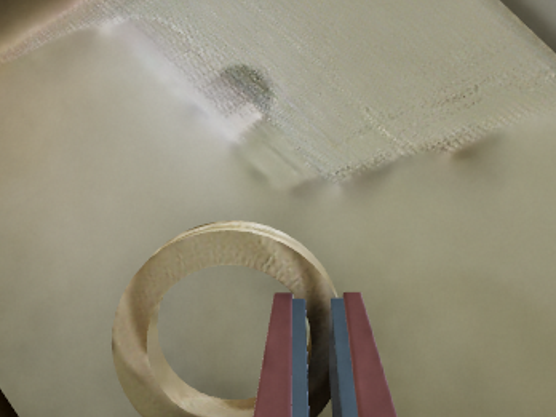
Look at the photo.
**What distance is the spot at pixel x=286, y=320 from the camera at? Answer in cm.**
12.4 cm

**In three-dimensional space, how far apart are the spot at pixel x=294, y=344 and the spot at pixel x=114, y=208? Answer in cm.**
11.2 cm

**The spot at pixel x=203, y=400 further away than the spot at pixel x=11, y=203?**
no

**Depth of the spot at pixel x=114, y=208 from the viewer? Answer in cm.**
20.8 cm

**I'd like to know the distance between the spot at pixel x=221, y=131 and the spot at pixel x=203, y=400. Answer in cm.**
10.2 cm

